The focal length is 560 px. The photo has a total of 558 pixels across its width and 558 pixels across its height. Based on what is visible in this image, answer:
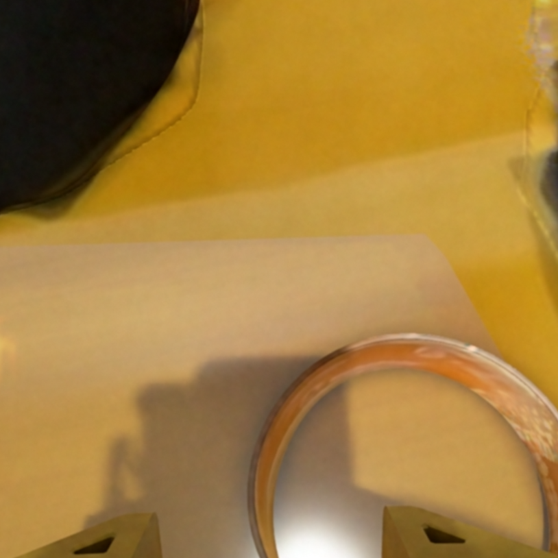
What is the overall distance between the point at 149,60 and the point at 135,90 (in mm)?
11

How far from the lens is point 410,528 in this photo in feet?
0.26

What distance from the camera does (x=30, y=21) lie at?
5.52 inches

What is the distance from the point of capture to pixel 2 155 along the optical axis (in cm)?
16.9

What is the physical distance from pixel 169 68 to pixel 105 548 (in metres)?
0.14

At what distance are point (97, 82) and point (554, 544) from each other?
0.576ft

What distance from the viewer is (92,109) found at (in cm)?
16.9

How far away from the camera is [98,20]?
14.6 cm

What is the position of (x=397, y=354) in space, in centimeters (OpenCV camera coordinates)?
(3.3, 2.0, 15.7)

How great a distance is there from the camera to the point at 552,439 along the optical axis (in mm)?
145

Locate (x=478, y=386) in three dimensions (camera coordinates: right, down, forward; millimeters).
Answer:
(56, 30, 161)

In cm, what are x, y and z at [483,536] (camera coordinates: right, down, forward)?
(2.7, 3.4, 7.8)

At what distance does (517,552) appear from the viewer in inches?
2.89

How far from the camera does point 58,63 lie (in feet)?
0.50

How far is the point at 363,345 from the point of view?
147 millimetres
